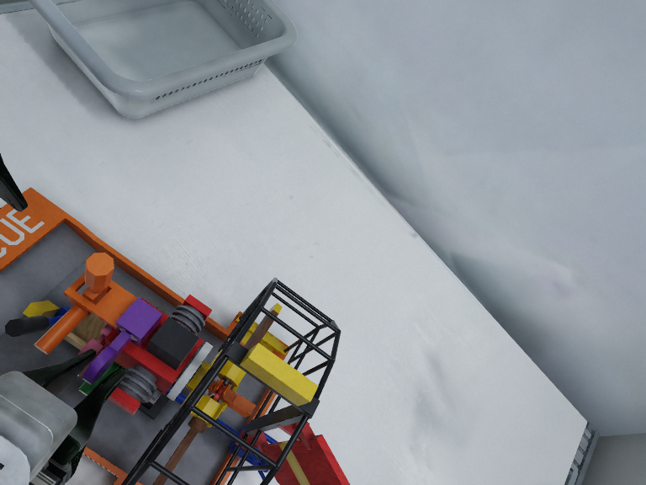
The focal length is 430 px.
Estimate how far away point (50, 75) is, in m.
0.628
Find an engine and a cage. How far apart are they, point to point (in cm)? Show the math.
Engine: pixel (156, 344), depth ~ 33.5 cm
Cage: pixel (285, 420), depth ~ 33.1 cm
Offset across the image ~ 11.6 cm
Depth offset = 33.5 - 33.1 = 0.4 cm
Distance = sqrt(offset across the image**2 + depth offset**2) = sqrt(11.6**2 + 0.4**2) = 11.6 cm
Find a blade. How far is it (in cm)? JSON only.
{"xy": [195, 422], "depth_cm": 36.5}
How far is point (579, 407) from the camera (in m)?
0.834
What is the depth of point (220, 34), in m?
0.810
